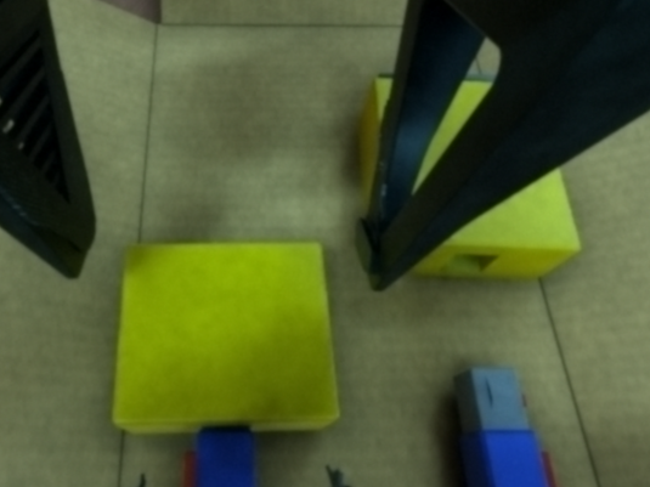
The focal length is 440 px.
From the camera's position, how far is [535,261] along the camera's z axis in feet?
0.544

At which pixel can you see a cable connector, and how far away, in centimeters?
[497,473], 12.4 centimeters

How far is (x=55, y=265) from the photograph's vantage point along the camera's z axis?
92 millimetres

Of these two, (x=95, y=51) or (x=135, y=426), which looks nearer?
(x=135, y=426)

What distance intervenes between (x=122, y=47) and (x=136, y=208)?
8.1 centimetres

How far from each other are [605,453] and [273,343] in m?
0.112

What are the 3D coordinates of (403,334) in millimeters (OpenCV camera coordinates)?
(25, 33, 159)

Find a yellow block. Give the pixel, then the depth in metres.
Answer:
[246, 320], 0.125 metres

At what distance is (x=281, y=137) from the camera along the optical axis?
0.633ft

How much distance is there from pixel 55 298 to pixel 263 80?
132mm

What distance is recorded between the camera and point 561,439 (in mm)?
152

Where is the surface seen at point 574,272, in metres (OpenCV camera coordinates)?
(0.085, 0.013, 0.180)

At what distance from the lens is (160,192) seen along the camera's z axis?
16.8 centimetres

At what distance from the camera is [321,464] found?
131 millimetres

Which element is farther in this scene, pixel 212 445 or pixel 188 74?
pixel 188 74

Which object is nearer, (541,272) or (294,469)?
(294,469)

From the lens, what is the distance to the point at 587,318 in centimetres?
17.1

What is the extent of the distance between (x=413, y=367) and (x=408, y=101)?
0.088 metres

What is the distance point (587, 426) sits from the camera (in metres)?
0.155
